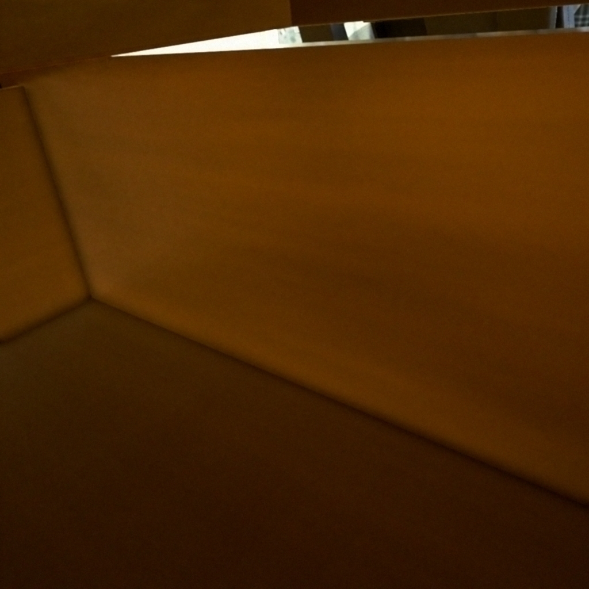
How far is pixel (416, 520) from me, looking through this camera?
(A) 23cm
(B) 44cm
A

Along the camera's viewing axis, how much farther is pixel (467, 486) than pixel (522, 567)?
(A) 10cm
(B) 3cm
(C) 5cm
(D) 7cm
B

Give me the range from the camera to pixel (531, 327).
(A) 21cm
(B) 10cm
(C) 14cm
A

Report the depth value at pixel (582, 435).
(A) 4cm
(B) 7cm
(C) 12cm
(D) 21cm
D

